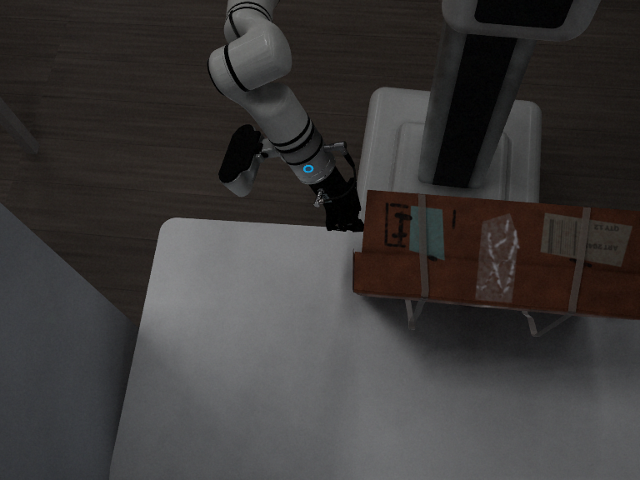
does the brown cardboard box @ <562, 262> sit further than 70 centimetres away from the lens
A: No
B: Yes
B
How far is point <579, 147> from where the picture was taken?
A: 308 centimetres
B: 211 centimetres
B
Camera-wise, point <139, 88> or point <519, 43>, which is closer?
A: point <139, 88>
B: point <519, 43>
B
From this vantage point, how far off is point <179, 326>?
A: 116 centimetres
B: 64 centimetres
A
